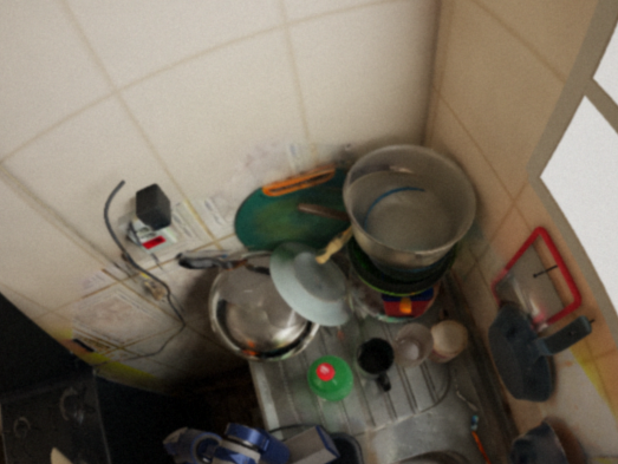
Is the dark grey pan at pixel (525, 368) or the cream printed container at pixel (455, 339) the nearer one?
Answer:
the dark grey pan
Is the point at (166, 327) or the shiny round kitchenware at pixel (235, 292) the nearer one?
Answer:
the shiny round kitchenware at pixel (235, 292)
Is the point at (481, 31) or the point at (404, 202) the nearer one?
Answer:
the point at (481, 31)
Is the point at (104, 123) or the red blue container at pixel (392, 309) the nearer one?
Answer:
the point at (104, 123)
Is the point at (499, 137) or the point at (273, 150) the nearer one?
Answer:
the point at (499, 137)
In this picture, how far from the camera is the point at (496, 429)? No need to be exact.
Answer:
67 centimeters
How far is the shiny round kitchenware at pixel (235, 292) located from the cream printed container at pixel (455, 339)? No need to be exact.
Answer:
48 centimeters
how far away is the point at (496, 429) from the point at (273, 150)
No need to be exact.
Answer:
76 centimeters
